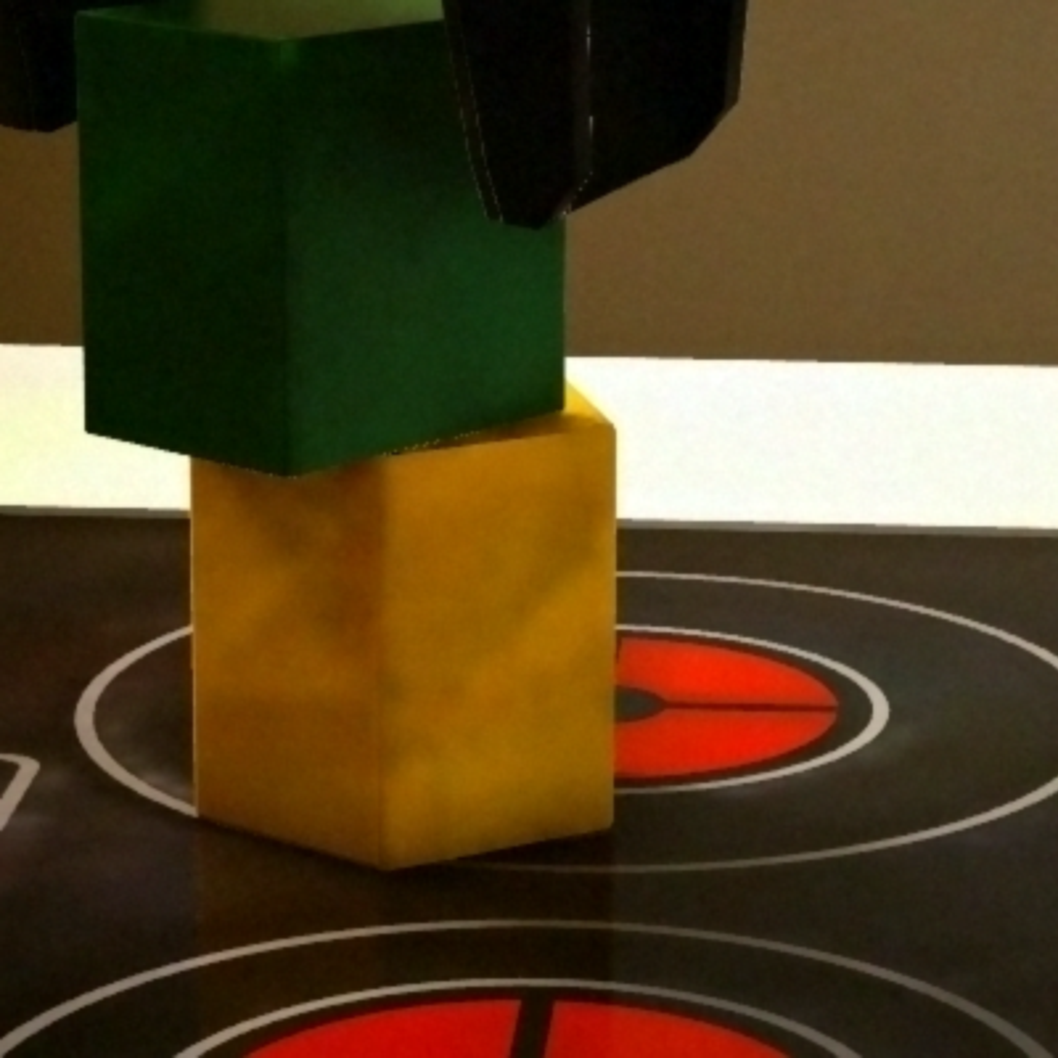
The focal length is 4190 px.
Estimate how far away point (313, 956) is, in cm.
36.4
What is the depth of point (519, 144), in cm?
35.1
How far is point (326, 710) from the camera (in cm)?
38.5
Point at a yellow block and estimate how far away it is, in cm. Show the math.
Position in the image: (342, 609)
Opposite edges: (193, 630), (615, 623)
Size in the image = sqrt((615 - 193)^2 + (630 - 623)^2) = 422 px
Real size: about 4.0 cm
Distance from the camera = focal length * real size / size in the image = 4190 * 4.0 / 422 = 39.7 cm
